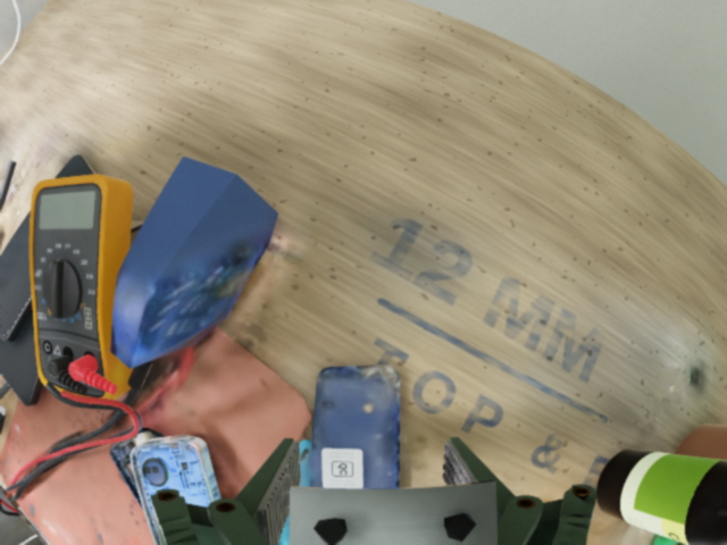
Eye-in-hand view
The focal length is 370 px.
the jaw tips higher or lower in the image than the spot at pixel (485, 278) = lower
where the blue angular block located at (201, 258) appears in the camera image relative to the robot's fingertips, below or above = above
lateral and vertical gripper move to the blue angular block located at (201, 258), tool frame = 9.7 cm left / 10.3 cm up
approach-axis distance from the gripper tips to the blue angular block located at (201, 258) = 2.3 cm
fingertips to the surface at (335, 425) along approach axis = 4.2 cm
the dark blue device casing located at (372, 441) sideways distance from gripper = 0.1 cm right
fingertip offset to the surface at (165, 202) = 12.0 cm left / 13.5 cm up / 1.4 cm forward
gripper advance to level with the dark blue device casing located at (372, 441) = 4.1 cm
